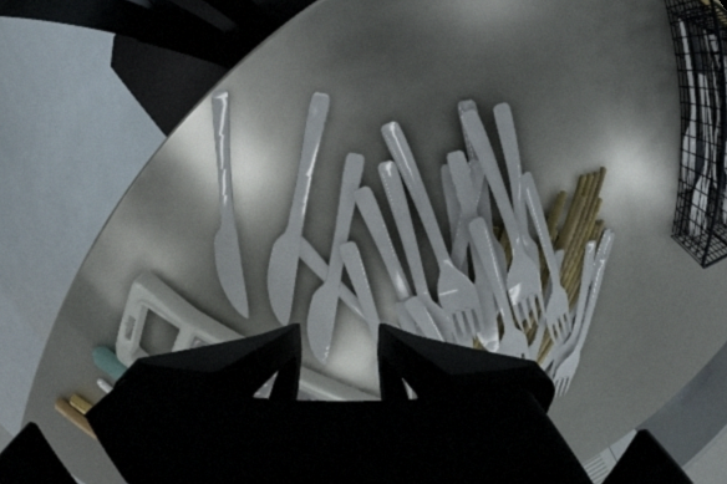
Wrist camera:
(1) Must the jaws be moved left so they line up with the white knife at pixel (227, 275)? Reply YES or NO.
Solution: YES
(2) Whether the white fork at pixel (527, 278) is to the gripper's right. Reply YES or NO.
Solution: YES
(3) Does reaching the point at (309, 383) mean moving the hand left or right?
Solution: left
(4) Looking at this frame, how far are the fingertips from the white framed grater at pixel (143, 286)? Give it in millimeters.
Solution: 165 mm
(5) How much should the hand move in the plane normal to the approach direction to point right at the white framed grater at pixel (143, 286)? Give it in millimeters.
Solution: left: 145 mm, down: 11 mm
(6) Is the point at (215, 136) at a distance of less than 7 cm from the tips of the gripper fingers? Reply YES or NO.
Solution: NO
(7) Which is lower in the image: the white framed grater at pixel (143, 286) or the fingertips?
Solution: the fingertips
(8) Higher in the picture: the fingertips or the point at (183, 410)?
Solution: the fingertips
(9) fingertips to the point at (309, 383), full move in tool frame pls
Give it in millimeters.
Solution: left: 26 mm, down: 98 mm, forward: 92 mm
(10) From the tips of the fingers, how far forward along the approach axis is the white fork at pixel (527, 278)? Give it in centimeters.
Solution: 7.7 cm
